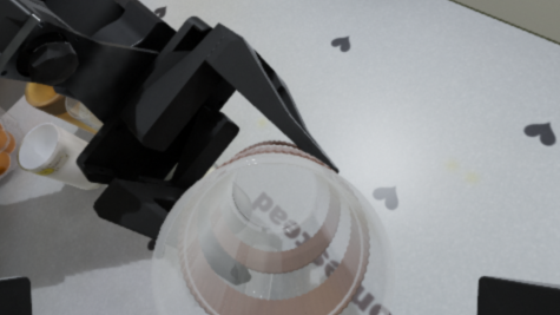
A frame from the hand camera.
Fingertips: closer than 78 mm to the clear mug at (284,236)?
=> nope
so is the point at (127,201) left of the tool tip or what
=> yep
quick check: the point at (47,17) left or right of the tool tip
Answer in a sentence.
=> Relative to the gripper, the point at (47,17) is on the left.
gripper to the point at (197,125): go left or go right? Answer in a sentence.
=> The lateral correction needed for the point at (197,125) is to the left.
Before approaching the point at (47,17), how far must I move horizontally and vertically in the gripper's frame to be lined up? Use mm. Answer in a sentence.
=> The in-plane displacement from the gripper axis to the point at (47,17) amounts to 80 mm left and 77 mm up.
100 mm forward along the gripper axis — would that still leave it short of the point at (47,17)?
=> nope
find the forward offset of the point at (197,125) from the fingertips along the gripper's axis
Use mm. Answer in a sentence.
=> Along the gripper's pointing direction, the point at (197,125) lies ahead of the fingertips by 144 mm.
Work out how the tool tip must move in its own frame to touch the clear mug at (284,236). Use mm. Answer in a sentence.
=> The fingertips will meet the clear mug at (284,236) after a gripper-frame move of 10 mm right, 35 mm down and 134 mm forward.
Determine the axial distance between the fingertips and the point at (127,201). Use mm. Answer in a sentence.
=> The approach depth from the fingertips to the point at (127,201) is about 91 mm.
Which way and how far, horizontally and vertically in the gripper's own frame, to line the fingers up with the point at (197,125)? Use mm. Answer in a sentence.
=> The in-plane displacement from the gripper axis to the point at (197,125) amounts to 44 mm left and 31 mm up.
